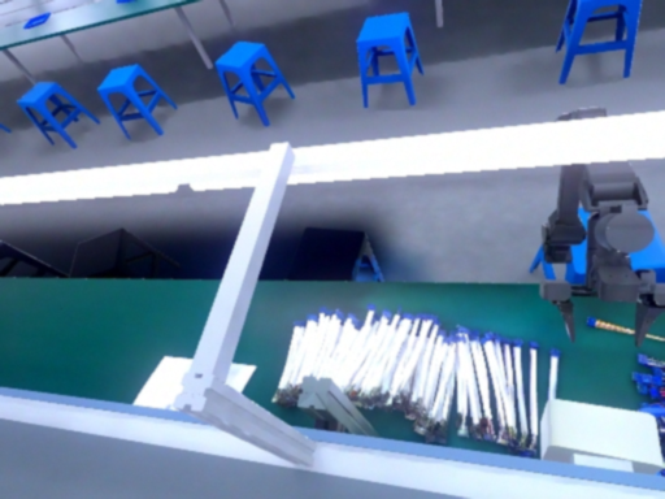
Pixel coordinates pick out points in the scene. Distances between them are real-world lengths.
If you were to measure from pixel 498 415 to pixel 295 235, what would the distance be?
1662mm

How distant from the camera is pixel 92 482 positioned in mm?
636

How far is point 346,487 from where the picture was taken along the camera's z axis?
537 mm

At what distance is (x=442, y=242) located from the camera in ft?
6.870

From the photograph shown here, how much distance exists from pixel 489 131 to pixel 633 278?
1.115 feet

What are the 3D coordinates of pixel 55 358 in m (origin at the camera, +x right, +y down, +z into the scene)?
(-0.913, 0.357, 1.369)

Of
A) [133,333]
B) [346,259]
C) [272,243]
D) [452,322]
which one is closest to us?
[452,322]

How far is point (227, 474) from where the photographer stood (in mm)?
587

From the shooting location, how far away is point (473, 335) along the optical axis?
101.0cm

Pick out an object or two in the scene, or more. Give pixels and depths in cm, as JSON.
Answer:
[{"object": "finished harness", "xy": [517, 348], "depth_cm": 97.1}, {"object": "sleeved assembly", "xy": [496, 387], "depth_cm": 92.8}]

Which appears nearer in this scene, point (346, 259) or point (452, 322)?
point (452, 322)

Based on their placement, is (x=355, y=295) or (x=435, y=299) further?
(x=355, y=295)

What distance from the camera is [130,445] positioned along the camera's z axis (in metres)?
0.655

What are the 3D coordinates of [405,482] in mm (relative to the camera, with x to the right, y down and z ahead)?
(92, 293, 522)

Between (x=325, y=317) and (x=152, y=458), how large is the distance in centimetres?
54.8

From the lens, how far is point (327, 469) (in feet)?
1.824

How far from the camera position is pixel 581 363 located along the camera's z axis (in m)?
0.927

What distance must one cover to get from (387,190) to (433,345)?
1506mm
